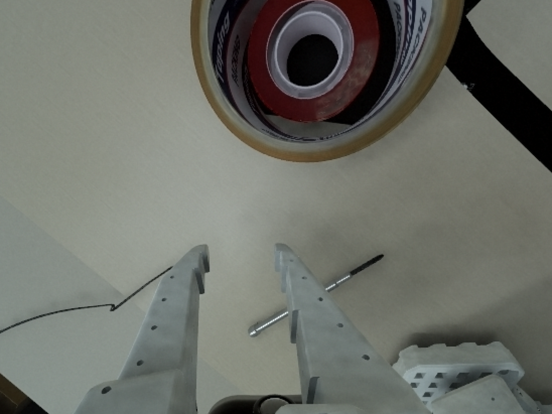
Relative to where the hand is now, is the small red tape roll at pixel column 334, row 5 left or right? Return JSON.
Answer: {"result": "right"}
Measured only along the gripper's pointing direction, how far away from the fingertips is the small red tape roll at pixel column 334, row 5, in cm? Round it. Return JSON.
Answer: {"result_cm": 4}
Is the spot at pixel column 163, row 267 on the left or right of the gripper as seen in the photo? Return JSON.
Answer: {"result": "left"}
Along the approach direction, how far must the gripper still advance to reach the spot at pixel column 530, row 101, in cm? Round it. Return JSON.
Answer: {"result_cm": 4}
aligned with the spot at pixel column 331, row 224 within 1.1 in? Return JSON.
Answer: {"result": false}
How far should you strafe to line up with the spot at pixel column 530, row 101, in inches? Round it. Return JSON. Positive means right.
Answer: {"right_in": 5}
